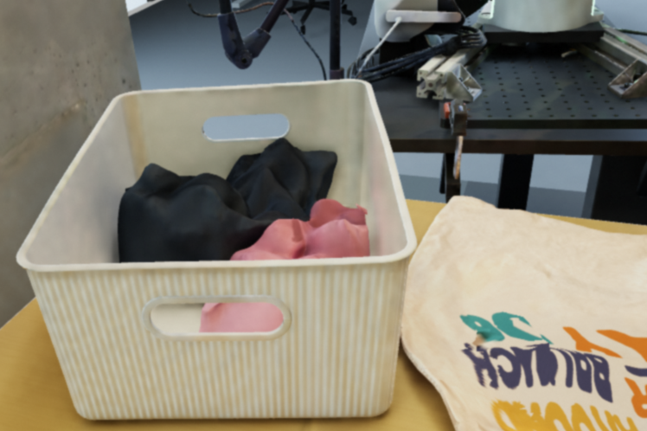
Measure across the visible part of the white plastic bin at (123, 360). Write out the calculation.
Actual span ≈ 29.2 cm
Edges: (16, 254), (415, 246)
Apparent span = √((415 − 16)² + (254 − 246)²) = 399 px
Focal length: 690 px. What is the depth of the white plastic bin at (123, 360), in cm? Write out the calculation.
Depth = focal length × actual span ÷ apparent span = 690 × 29.2 ÷ 399 = 50.5 cm
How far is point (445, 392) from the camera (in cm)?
54.1
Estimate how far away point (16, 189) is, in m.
0.703
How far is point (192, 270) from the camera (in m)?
0.478
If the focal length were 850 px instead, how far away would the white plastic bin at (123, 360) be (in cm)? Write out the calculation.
Depth = focal length × actual span ÷ apparent span = 850 × 29.2 ÷ 399 = 62.2 cm
